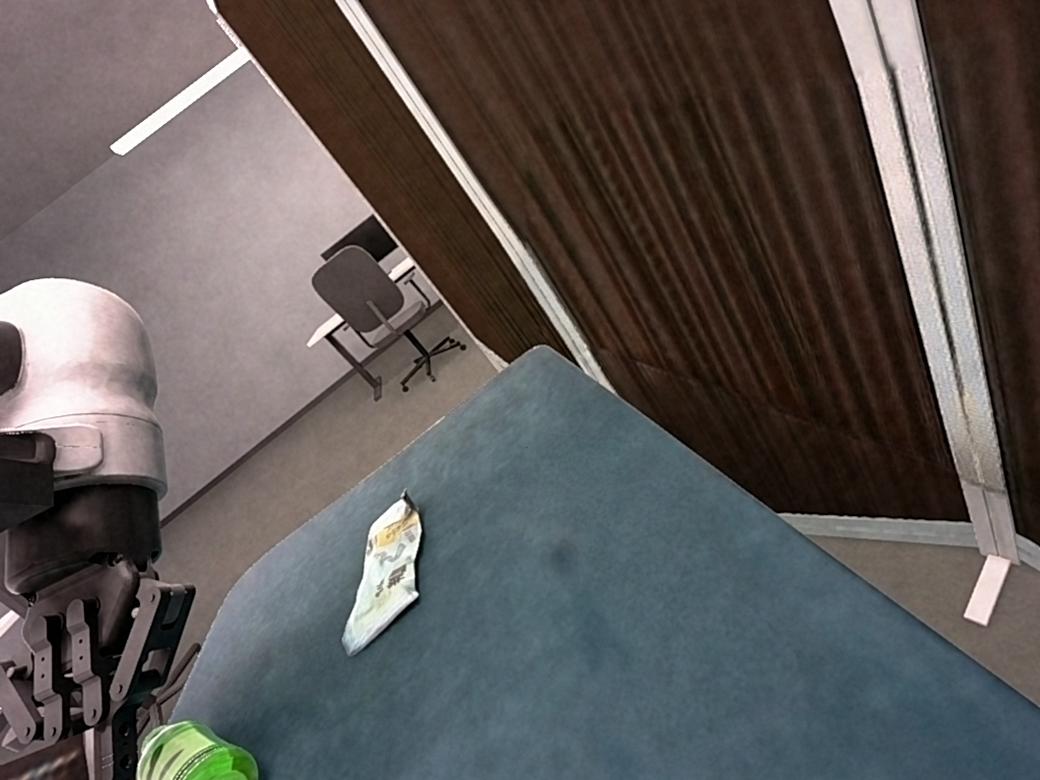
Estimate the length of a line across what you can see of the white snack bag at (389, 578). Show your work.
Physical size ≈ 17.0 cm
Edge pixels: (375, 636), (410, 498)
Apparent size = √((410 - 375)² + (636 - 498)²) = 142 px
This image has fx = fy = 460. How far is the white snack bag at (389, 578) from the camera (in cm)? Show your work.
Distance = focal length · physical size / apparent size = 460 · 17.0 / 142 = 55.1 cm
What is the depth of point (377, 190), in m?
1.303
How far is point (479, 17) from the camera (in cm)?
61.0
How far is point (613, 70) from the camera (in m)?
0.581
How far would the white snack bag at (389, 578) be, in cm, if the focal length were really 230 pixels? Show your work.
Distance = focal length · physical size / apparent size = 230 · 17.0 / 142 = 27.5 cm
